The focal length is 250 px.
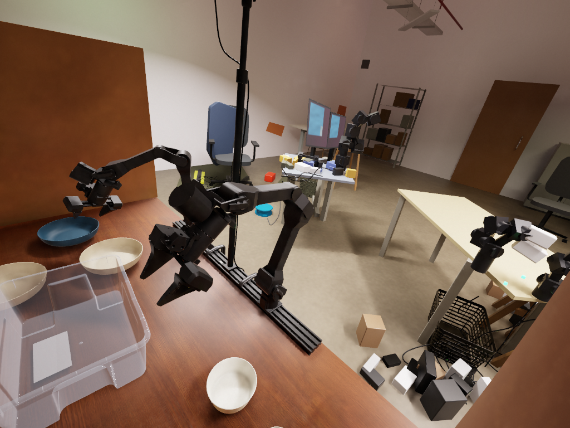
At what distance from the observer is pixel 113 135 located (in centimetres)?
122.8

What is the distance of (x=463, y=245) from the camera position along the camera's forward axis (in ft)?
4.934

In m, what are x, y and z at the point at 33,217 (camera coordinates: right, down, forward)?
(-1.154, 0.017, 1.148)

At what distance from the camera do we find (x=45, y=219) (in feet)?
3.841

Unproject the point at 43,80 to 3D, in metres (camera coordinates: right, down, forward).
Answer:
(-0.950, -0.524, 0.982)

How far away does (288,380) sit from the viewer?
26.27 inches

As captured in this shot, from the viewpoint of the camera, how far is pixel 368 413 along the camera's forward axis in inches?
24.55

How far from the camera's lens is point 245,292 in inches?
36.13

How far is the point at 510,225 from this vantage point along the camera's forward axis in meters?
1.151

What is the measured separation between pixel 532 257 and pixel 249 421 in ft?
4.371

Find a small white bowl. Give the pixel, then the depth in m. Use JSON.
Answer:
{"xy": [226, 396], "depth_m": 0.612}

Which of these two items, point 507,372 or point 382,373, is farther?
point 382,373

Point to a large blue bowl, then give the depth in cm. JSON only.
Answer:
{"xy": [67, 231], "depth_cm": 110.1}

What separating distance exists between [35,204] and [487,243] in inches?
83.38

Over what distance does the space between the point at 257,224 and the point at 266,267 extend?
2.088 metres

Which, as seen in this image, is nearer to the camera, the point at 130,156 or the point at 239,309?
the point at 239,309

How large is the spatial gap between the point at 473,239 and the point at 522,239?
18.2cm

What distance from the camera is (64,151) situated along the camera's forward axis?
3.686 feet

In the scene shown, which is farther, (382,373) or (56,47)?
(382,373)
